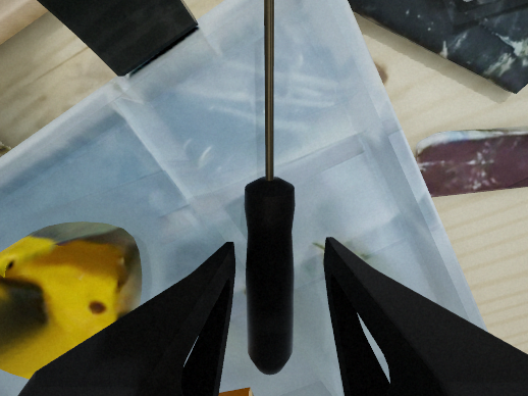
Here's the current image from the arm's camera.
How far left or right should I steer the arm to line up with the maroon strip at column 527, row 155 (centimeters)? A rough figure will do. right 13 centimeters
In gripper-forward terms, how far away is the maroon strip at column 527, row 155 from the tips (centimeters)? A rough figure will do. 5 centimeters
